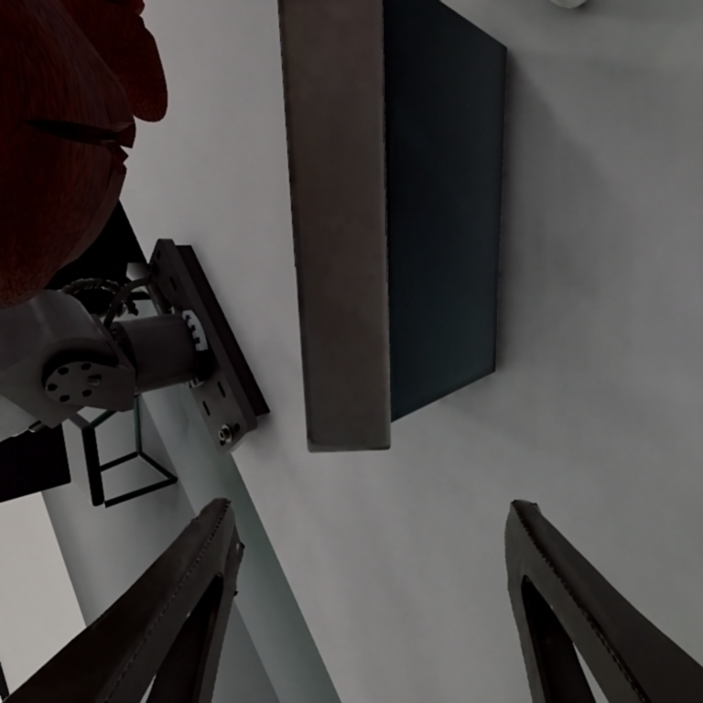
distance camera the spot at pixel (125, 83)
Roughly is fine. Its depth is about 0.18 metres.
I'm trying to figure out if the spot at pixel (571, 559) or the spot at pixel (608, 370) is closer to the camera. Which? The spot at pixel (571, 559) is the nearer one.
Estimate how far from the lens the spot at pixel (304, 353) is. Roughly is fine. It's 0.14 metres away.
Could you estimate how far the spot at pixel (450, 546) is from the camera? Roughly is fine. The camera is 0.26 metres from the spot at pixel (450, 546).
